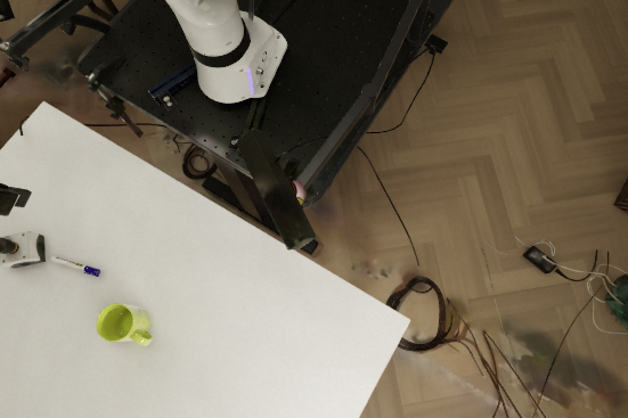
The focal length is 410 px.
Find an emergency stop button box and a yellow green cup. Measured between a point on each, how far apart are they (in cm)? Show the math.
Emergency stop button box: pixel (22, 251), depth ≈ 100.2 cm
Yellow green cup: pixel (128, 328), depth ≈ 100.8 cm
Difference in the image plane ≈ 32.2 cm
Depth difference = 100.8 - 100.2 = 0.6 cm
Straight-line distance = √(difference in the image plane² + depth difference²) = √(32.2² + 0.6²) = 32.2 cm
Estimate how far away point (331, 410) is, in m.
0.97
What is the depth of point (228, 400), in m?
0.97
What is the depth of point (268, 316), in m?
1.03
